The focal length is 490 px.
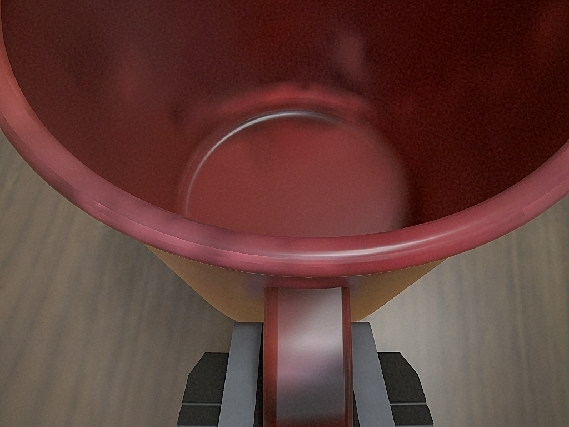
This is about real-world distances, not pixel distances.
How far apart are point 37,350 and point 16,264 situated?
32mm

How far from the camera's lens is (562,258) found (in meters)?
0.17

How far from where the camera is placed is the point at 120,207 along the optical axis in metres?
0.05

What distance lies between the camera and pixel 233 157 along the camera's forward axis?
0.499ft

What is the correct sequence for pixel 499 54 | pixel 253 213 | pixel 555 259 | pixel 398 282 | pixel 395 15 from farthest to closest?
pixel 555 259
pixel 253 213
pixel 395 15
pixel 499 54
pixel 398 282

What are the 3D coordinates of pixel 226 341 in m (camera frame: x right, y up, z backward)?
(-0.019, -0.042, -0.162)

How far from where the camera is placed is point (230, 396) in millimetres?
74

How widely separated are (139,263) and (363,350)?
111 mm

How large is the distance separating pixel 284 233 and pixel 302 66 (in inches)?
1.92

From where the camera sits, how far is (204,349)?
0.16 meters

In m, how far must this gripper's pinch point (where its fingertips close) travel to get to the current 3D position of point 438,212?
0.06

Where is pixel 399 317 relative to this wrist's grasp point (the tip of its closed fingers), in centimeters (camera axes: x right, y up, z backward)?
(3.5, -0.4, -7.6)

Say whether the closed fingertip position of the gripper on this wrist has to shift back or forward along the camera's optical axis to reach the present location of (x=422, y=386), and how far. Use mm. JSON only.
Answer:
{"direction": "forward", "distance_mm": 67}

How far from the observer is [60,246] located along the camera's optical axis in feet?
0.58

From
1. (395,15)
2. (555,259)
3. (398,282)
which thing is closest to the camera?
(398,282)

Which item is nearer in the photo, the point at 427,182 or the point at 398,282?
the point at 398,282

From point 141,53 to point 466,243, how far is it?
87 millimetres

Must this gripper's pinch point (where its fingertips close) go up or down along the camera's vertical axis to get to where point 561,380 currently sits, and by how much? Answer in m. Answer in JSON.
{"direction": "down", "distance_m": 0.022}

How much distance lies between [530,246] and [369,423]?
13.1cm

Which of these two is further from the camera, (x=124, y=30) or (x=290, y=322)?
(x=124, y=30)

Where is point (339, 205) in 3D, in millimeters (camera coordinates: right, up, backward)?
(16, 2, -145)

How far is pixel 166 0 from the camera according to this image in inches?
4.28

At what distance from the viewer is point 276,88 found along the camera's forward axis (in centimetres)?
15.1

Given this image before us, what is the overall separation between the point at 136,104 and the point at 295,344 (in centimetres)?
7.4

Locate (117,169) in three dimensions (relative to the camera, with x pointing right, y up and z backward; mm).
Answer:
(-34, 9, -99)

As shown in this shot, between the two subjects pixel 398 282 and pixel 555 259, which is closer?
pixel 398 282

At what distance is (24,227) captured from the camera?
17.9cm
